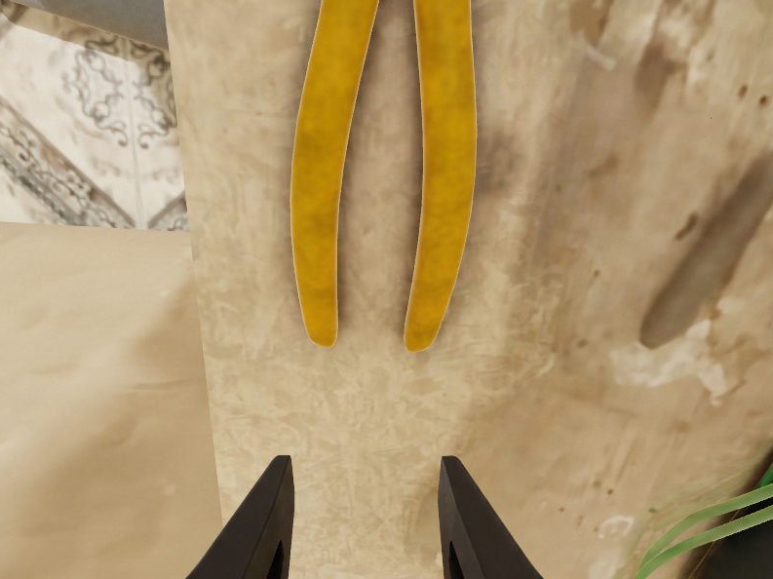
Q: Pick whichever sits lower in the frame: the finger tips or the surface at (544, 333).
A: In the frame, the finger tips appear lower than the surface at (544, 333).
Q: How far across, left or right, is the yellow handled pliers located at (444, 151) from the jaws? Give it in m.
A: About 0.022m right, I think.
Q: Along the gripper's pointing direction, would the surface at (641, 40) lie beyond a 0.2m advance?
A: no
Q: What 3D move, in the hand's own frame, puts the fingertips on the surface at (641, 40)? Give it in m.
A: The gripper should go 0.080m right, 0.077m up and 0.087m forward.
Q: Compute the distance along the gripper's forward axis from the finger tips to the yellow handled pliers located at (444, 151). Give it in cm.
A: The yellow handled pliers located at (444, 151): 6.8cm.
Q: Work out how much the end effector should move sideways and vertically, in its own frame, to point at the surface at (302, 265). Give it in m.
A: You'd move 0.021m left and 0.012m up.
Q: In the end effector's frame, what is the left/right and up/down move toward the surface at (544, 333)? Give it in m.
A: Move the gripper 0.068m right and 0.025m down.
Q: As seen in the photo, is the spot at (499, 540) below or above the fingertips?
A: The spot at (499, 540) appears below the fingertips in the photo.
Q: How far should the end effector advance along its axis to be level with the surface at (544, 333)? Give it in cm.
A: 8.6cm in the pointing direction.
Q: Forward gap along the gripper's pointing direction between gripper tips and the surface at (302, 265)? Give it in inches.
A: It's 2.8in.
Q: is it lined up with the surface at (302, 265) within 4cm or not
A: yes
